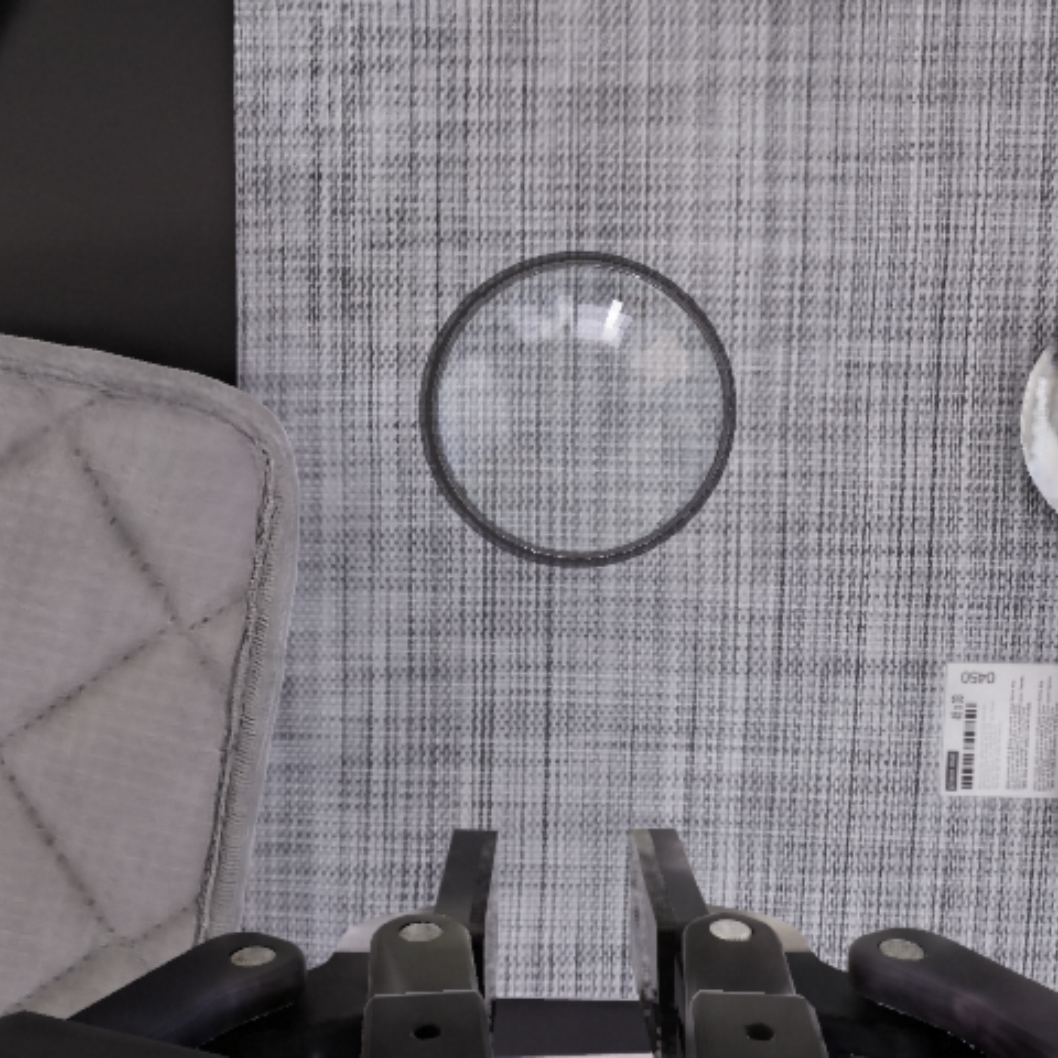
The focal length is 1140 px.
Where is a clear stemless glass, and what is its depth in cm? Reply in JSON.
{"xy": [598, 360], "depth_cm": 35.9}
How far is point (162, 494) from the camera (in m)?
0.260
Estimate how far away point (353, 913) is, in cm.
38.4
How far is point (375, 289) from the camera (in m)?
0.366
